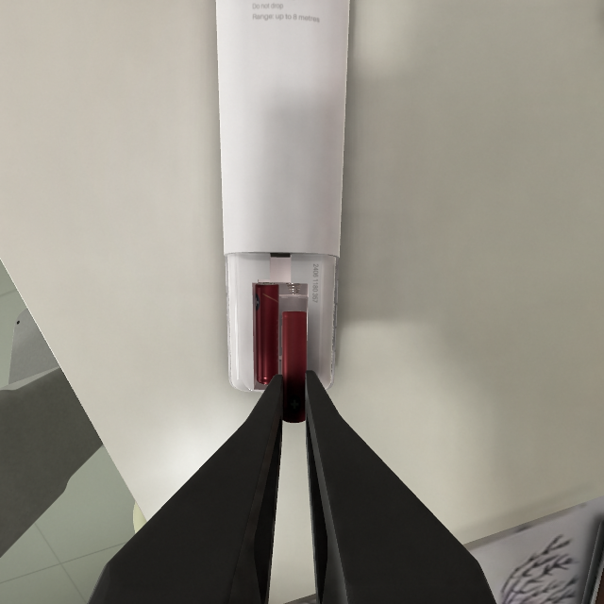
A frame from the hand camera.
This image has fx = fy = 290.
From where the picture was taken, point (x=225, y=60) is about four inches away.
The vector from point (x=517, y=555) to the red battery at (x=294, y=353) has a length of seven inches.
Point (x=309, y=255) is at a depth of five inches.
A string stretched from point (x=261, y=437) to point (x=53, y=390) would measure twenty-three inches.
